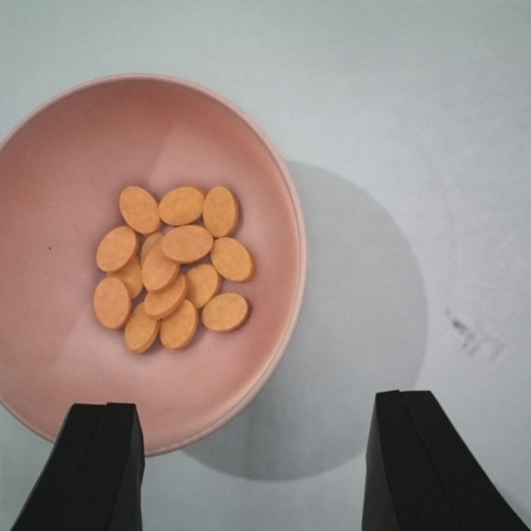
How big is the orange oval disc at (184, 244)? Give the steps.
Physical size: about 2.3 cm
Endpoints: (159, 251), (213, 237)
Apparent size = sqrt((213 - 159)^2 + (251 - 237)^2) = 56 px
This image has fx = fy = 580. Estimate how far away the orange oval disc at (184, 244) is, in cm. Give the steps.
Depth = focal length * physical size / apparent size = 580 * 2.3 / 56 = 23.8 cm
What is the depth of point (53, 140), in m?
0.224
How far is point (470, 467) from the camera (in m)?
0.097
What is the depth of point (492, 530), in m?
0.086
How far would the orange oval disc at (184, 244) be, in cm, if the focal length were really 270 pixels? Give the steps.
Depth = focal length * physical size / apparent size = 270 * 2.3 / 56 = 11.1 cm
